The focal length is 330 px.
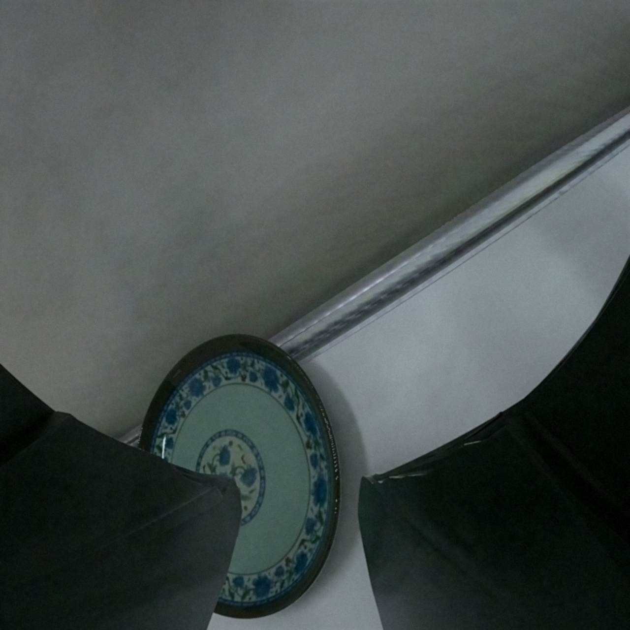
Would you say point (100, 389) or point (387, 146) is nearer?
point (387, 146)

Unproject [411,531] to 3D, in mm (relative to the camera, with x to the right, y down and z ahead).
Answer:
(13, 29, 36)

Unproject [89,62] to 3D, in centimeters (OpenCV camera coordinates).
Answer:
(-8.2, -9.2, 7.3)

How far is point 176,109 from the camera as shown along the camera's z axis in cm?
10.3

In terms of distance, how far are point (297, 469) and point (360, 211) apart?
0.137 meters

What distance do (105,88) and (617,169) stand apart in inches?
8.98

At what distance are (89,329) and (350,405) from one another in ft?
0.557

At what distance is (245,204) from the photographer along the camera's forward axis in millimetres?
150

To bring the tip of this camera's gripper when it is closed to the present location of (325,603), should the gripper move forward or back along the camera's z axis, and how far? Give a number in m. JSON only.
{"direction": "forward", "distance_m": 0.033}

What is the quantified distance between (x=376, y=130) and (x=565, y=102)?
5.67 inches

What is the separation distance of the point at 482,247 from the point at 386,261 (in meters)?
0.075

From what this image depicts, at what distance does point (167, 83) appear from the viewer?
9.3cm

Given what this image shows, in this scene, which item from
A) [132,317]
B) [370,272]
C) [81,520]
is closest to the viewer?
[81,520]

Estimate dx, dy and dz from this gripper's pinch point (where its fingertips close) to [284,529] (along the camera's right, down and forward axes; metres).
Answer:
(-0.010, 0.062, 0.054)

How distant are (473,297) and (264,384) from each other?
107mm

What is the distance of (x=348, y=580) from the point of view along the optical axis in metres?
0.105

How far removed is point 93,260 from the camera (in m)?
0.142

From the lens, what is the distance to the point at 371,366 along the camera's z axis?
140mm

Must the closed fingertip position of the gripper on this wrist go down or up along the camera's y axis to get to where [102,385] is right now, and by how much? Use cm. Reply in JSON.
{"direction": "down", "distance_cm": 2.5}

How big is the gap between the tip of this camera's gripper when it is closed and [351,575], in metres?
0.083

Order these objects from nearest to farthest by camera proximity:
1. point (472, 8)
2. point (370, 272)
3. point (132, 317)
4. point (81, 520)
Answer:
point (81, 520), point (472, 8), point (132, 317), point (370, 272)

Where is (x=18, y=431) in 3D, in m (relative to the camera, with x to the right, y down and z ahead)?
(-0.024, 0.010, 0.018)

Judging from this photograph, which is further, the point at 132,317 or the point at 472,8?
the point at 132,317

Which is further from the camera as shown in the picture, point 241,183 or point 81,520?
point 241,183

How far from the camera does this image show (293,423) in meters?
0.144

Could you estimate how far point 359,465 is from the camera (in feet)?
0.410

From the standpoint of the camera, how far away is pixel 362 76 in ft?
0.370
